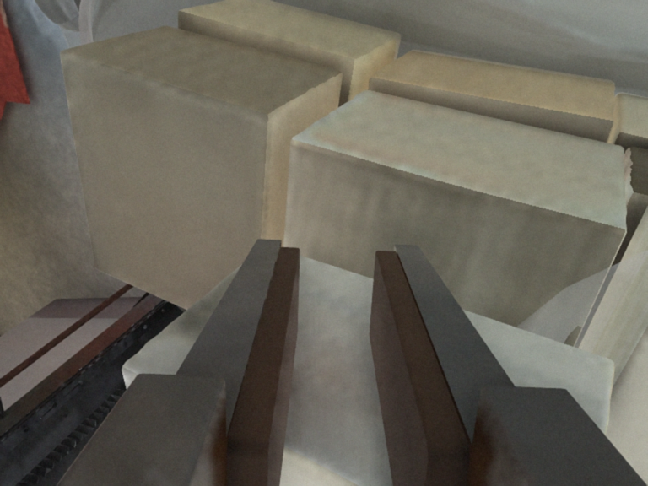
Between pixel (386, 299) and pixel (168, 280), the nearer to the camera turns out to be pixel (386, 299).
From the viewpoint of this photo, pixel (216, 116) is 14.4 cm away.
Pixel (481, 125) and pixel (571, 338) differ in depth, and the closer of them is pixel (571, 338).
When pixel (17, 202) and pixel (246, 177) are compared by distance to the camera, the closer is pixel (246, 177).
